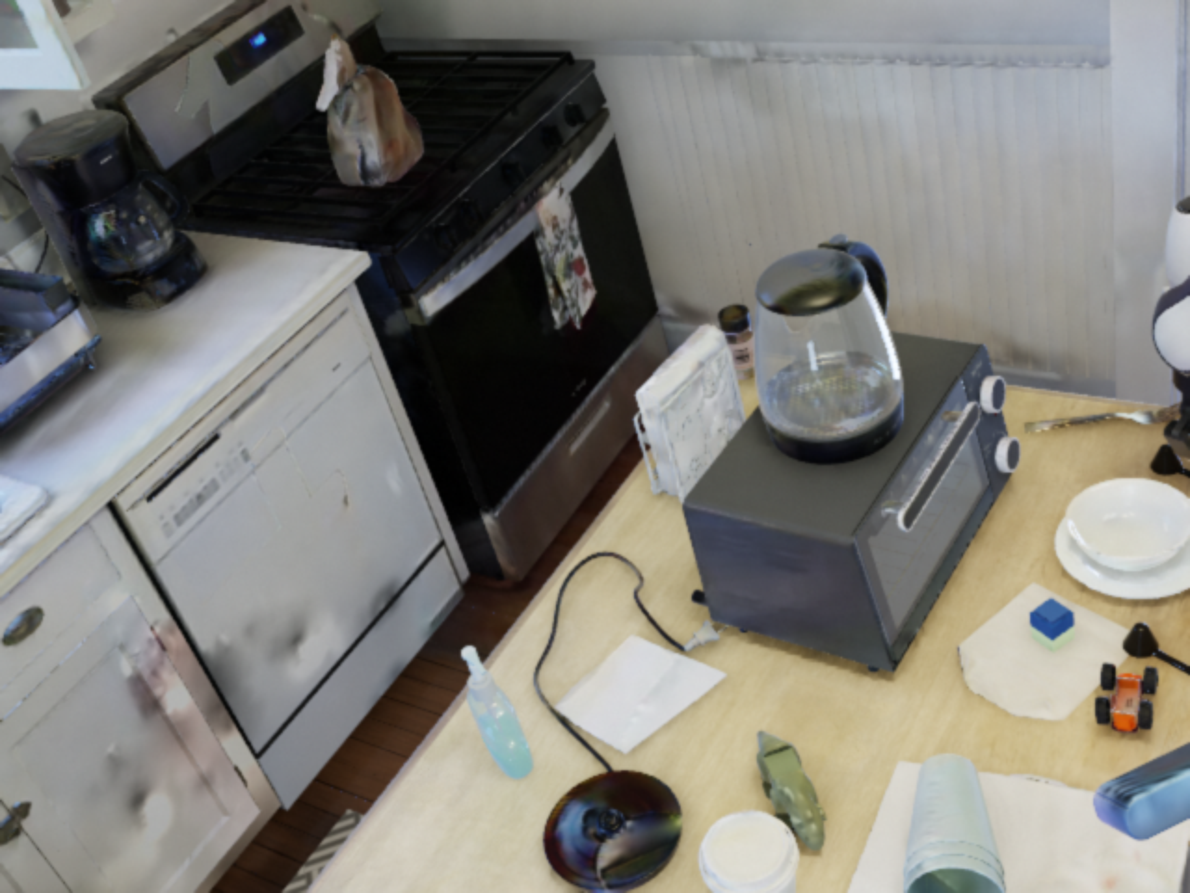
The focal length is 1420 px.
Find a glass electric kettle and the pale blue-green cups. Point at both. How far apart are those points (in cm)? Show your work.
Glass electric kettle: at (832, 328), depth ≈ 143.6 cm
Pale blue-green cups: at (954, 830), depth ≈ 127.6 cm
Offset in the image plane ≈ 47.1 cm
Depth offset = 143.6 - 127.6 = 16.0 cm
Total distance = √(offset in the image plane² + depth offset²) = √(47.1² + 16.0²) = 49.7 cm
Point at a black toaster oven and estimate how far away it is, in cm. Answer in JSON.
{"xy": [878, 559], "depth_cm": 147.1}
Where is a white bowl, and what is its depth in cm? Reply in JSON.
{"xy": [1116, 534], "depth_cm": 162.5}
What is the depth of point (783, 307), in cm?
143.9
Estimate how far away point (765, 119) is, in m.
3.038
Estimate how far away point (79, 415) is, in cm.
239.2
